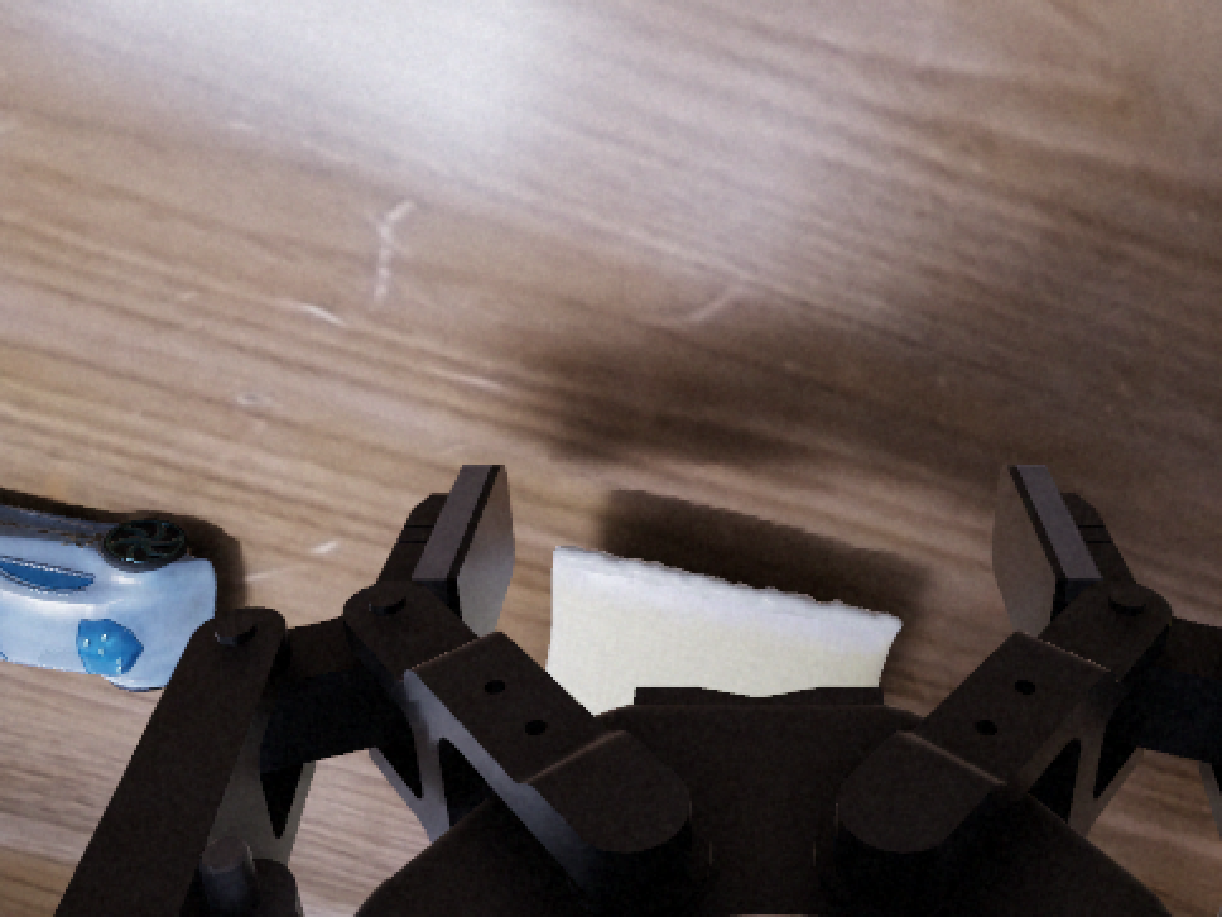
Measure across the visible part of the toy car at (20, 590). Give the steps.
Real size ≈ 3.0 cm
Edges: (7, 661), (35, 510)
Size in the image = sqrt((35 - 7)^2 + (661 - 510)^2) = 154 px
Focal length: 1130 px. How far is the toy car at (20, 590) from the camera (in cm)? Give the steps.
Distance from the camera = focal length * real size / size in the image = 1130 * 3.0 / 154 = 22.0 cm
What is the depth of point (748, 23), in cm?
18.8
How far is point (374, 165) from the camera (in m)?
0.199
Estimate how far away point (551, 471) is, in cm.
22.8
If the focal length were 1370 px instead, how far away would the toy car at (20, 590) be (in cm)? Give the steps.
Distance from the camera = focal length * real size / size in the image = 1370 * 3.0 / 154 = 26.7 cm
